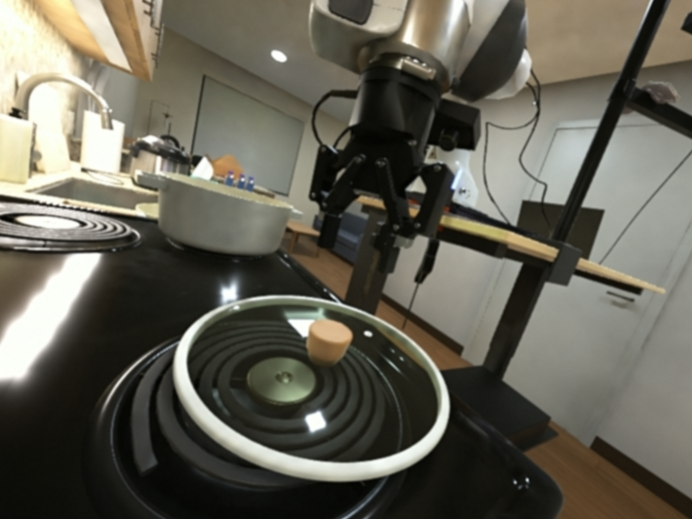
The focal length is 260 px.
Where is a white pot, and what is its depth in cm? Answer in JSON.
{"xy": [245, 217], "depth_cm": 46.3}
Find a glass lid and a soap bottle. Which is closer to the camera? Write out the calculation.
Glass lid: at (384, 415), depth ≈ 19.8 cm
Soap bottle: at (8, 141), depth ≈ 73.7 cm
Comparison: 19.8 < 73.7
Answer: glass lid
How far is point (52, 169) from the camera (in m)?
1.056
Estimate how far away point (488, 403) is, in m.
1.103
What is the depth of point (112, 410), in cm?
16.1
